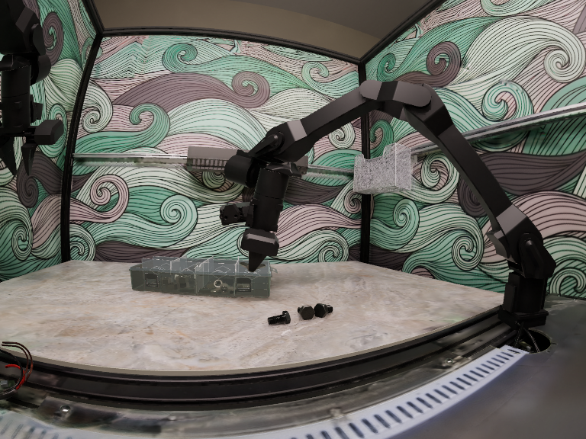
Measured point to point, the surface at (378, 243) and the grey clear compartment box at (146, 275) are 861 millimetres apart.
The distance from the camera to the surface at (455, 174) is 698 millimetres.
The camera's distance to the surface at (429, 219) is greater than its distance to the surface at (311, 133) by 360 millimetres.
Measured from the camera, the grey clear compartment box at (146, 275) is 477 millimetres away.
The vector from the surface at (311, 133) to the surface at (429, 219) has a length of 566 millimetres.
